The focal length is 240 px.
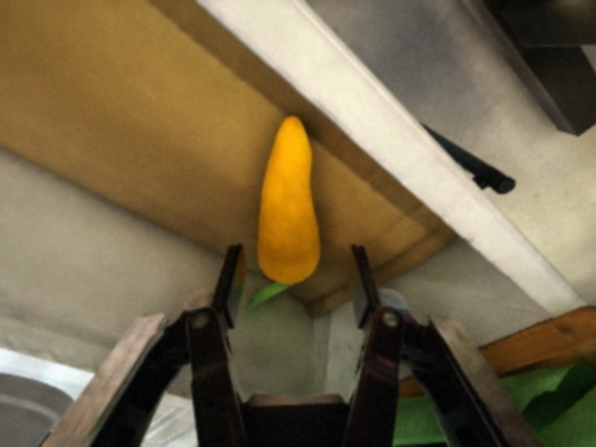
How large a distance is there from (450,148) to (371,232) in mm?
197

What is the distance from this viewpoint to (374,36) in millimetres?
490

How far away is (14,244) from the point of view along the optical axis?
127 millimetres

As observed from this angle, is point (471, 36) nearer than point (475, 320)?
No

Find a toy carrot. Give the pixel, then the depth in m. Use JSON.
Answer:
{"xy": [284, 218], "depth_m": 0.129}

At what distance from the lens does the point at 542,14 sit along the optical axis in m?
0.360

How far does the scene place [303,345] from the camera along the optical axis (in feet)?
0.660

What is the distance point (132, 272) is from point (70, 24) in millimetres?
128

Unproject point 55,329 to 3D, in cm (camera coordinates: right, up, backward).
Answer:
(-11.6, -5.1, -11.5)

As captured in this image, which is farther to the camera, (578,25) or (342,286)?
(578,25)

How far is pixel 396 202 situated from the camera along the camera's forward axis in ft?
0.486

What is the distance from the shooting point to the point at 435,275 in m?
0.151

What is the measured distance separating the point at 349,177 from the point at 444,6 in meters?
0.563

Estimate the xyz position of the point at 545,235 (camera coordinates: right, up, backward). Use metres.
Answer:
(0.797, -0.039, -0.775)

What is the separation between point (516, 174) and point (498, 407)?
817 mm

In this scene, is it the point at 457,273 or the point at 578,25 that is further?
the point at 578,25

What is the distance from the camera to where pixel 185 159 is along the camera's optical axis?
0.141m

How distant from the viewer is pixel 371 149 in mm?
61
